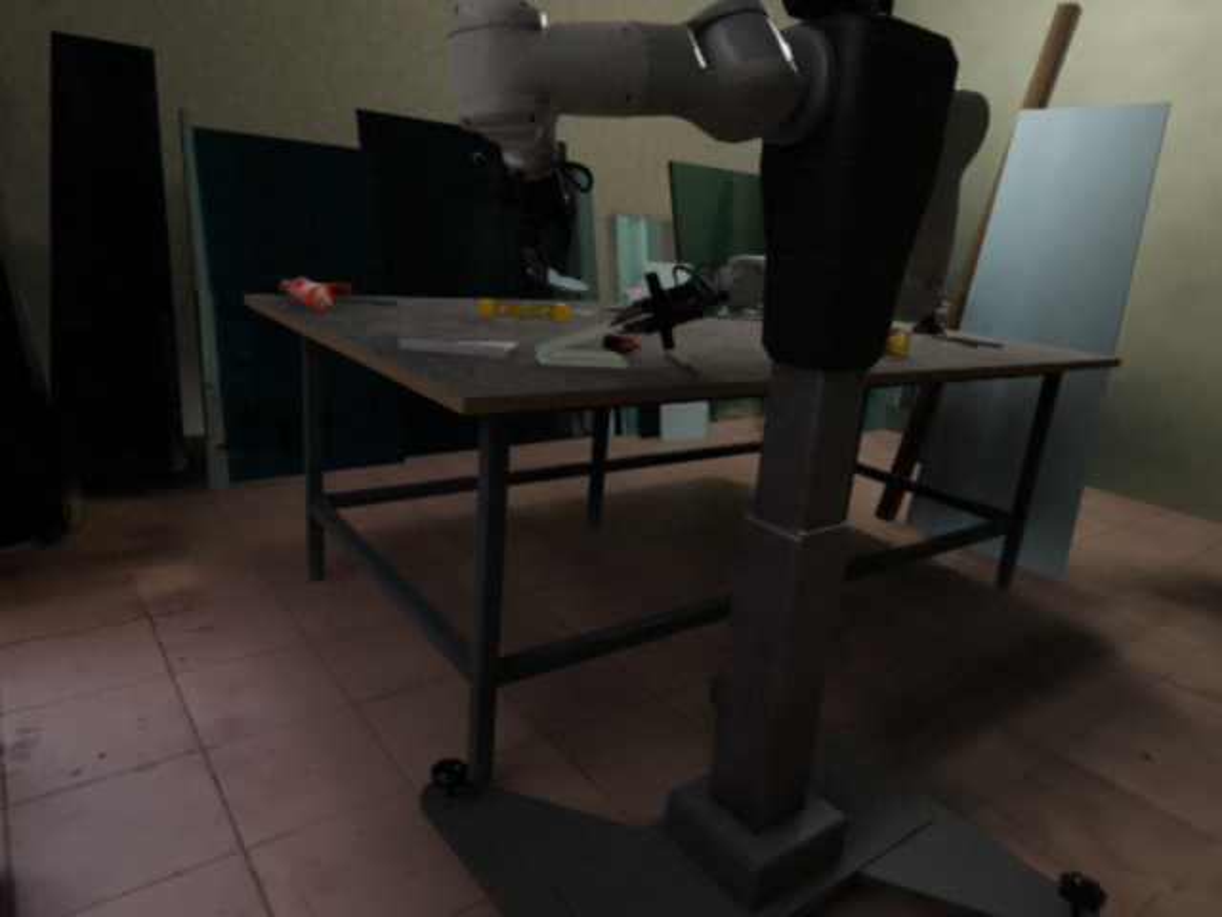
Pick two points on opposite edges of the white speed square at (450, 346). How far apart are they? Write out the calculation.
Physical size ≈ 20.1 cm
Edge pixels: (399, 345), (509, 349)
Size in pixels = sqrt((509 - 399)^2 + (349 - 345)^2) = 110 px
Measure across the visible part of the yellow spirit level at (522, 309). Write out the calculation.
Physical size ≈ 23.2 cm
Edge pixels: (479, 307), (568, 312)
Size in pixels = sqrt((568 - 479)^2 + (312 - 307)^2) = 89 px
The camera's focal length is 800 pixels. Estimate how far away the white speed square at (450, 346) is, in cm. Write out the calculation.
Depth = focal length * physical size / size in pixels = 800 * 20.1 / 110 = 146.2 cm
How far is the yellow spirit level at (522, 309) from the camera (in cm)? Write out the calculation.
Depth = focal length * physical size / size in pixels = 800 * 23.2 / 89 = 208.5 cm
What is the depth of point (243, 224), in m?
2.844
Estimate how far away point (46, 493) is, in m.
2.257
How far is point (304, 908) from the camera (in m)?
1.206
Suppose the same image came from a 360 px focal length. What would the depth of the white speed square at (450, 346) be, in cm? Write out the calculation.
Depth = focal length * physical size / size in pixels = 360 * 20.1 / 110 = 65.8 cm
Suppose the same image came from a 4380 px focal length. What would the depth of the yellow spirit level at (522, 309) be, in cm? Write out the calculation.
Depth = focal length * physical size / size in pixels = 4380 * 23.2 / 89 = 1141.8 cm
